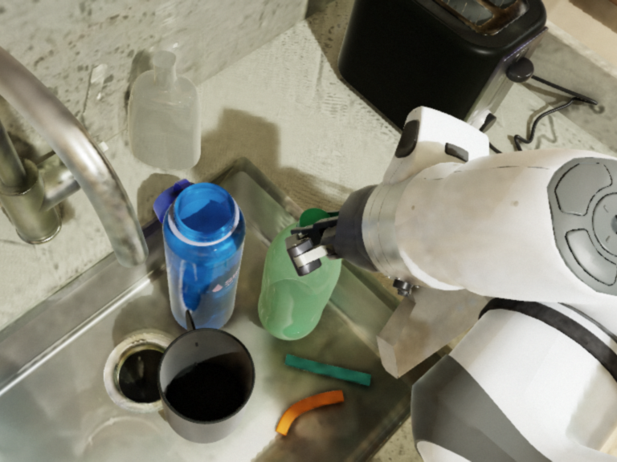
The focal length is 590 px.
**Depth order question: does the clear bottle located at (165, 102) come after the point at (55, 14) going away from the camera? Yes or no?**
yes

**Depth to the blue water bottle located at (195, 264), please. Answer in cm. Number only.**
62.6

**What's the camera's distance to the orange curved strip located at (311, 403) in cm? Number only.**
79.9

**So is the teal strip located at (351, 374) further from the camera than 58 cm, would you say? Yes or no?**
yes

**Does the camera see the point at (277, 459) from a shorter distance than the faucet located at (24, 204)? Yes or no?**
no

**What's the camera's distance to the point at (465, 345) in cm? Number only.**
36.4

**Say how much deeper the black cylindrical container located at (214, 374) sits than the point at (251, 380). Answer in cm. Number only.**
10.8

